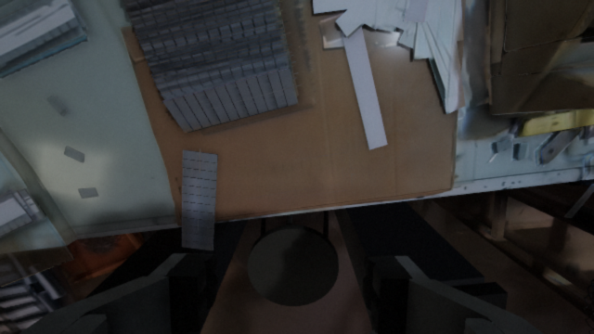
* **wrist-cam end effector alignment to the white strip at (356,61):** right 2.5 inches / up 5.1 inches
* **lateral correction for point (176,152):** left 5.3 inches
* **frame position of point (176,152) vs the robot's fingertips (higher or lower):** higher
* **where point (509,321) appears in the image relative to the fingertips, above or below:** below
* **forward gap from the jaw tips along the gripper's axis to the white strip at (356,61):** 6.8 inches
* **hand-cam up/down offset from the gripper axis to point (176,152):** up 1.4 inches
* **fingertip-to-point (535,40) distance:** 11.0 inches
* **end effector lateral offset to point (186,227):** left 5.3 inches
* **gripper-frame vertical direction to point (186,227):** down
